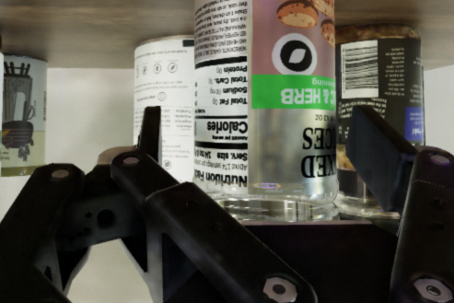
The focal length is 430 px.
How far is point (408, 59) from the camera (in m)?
0.241
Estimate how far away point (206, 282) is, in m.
0.081
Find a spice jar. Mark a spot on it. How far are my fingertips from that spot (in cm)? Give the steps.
Where the fingertips would meet: pixel (251, 121), depth ~ 17.0 cm
Spice jar: pixel (274, 108), depth ~ 13.9 cm
Forward = object depth - fingertip depth = 13.9 - 17.0 = -3.1 cm
Right of the fingertips ~ 0.2 cm
Down from the fingertips ~ -0.5 cm
Total distance = sqrt(forward**2 + right**2 + down**2) = sqrt((-3.1)**2 + 0.2**2 + (-0.5)**2) = 3.1 cm
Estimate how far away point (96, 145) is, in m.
0.539
